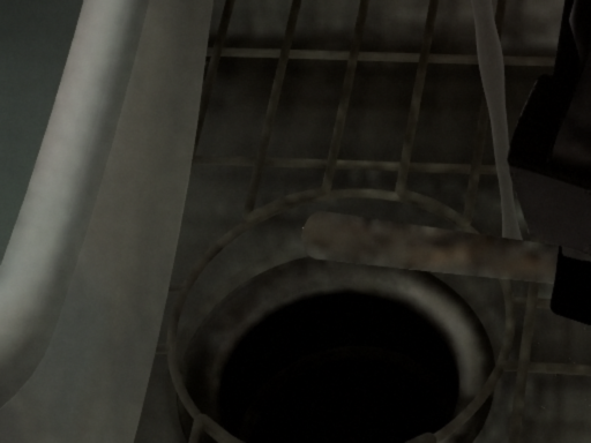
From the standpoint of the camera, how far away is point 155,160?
733mm

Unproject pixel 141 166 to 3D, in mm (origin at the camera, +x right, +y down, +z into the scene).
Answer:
(-49, -17, 713)

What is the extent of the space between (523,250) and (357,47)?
0.318 meters

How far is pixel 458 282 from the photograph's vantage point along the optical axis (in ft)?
2.681

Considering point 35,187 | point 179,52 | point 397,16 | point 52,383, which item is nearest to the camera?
point 35,187

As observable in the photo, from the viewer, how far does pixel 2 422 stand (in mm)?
600

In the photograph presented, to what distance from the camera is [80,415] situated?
2.160ft

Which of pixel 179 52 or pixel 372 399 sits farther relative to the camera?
pixel 372 399

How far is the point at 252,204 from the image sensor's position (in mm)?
816

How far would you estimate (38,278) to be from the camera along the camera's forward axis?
22.41 inches

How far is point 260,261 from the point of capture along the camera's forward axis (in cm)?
83.5

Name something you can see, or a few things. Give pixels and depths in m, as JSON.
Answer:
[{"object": "metal sink grid", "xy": [335, 145], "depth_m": 0.827}]

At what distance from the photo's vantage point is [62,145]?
0.596 meters

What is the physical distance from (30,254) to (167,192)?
18.4 centimetres

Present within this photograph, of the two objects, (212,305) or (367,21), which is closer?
(212,305)

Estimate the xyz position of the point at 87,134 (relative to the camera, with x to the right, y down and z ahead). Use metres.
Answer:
(-0.056, -0.023, 0.600)

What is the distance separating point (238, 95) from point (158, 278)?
0.156m

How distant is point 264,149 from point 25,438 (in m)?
0.242
